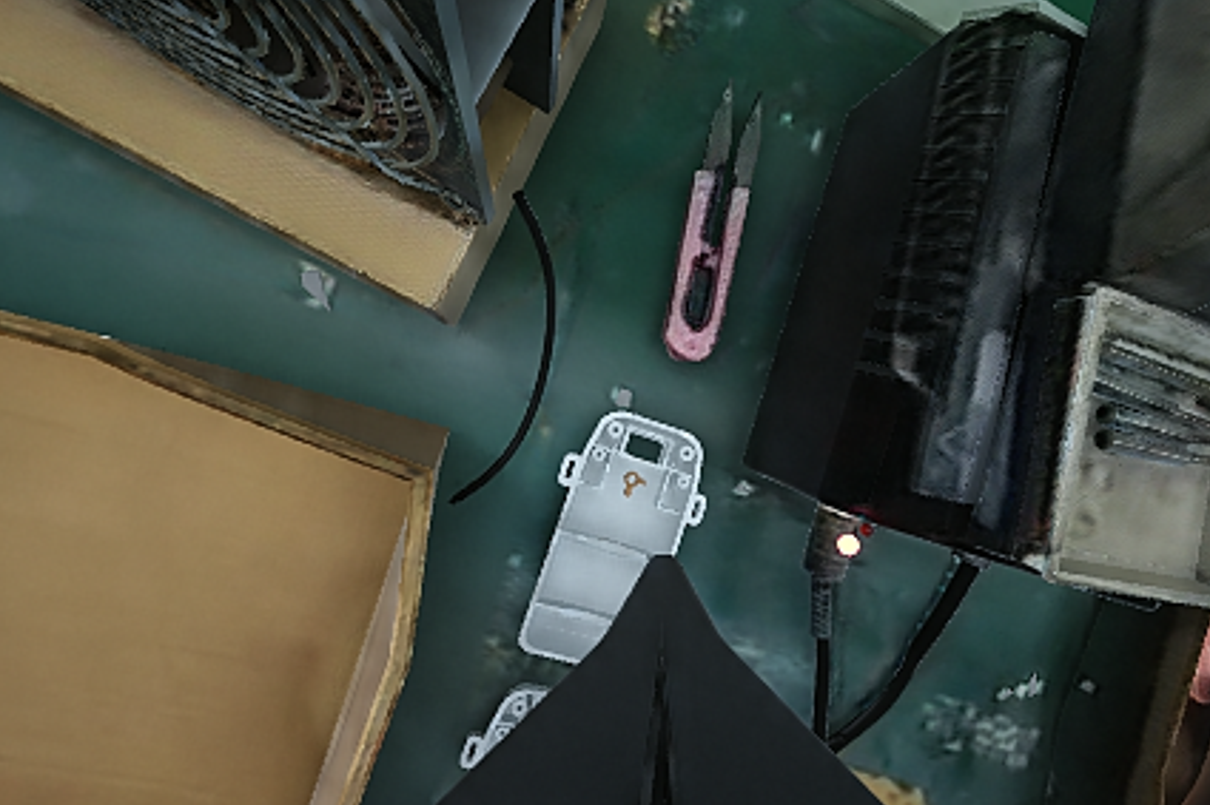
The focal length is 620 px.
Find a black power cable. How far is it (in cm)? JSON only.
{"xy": [938, 621], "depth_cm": 23.8}
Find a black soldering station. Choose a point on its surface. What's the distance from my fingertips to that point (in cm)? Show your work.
Where the fingertips would meet: pixel (664, 583), depth ≈ 11.4 cm
Black soldering station: pixel (881, 371), depth ≈ 16.7 cm
Forward = object depth - fingertip depth = 16.7 - 11.4 = 5.3 cm
Right of the fingertips ≈ 5.9 cm
Down from the fingertips ≈ -4.2 cm
Straight-line distance = sqrt(forward^2 + right^2 + down^2) = sqrt(5.3^2 + 5.9^2 + (-4.2)^2) = 9.0 cm
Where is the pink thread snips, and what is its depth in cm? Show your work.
Position in the image: (707, 300)
Opposite edges: (684, 360), (731, 132)
Apparent size = sqrt((731 - 684)^2 + (360 - 132)^2) = 233 px
Real size ≈ 8.6 cm
Depth = focal length * real size / apparent size = 620 * 8.6 / 233 = 22.9 cm
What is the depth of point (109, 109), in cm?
14.4
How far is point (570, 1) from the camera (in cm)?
16.8
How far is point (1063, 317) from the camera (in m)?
0.149
